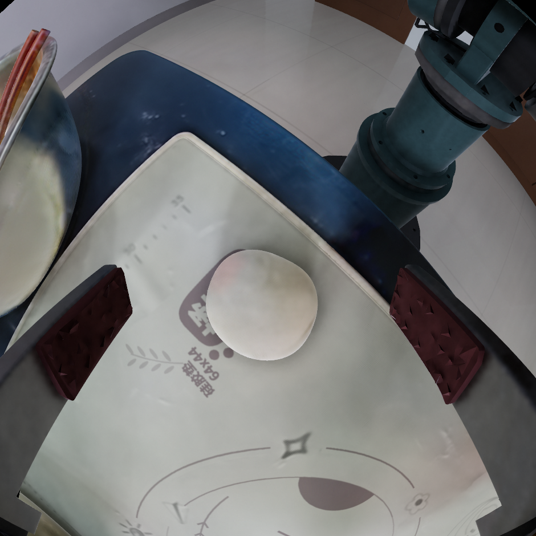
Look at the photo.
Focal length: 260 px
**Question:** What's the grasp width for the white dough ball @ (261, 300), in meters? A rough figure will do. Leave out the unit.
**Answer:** 0.06

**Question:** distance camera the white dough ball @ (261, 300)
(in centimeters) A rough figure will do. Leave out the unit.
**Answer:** 13

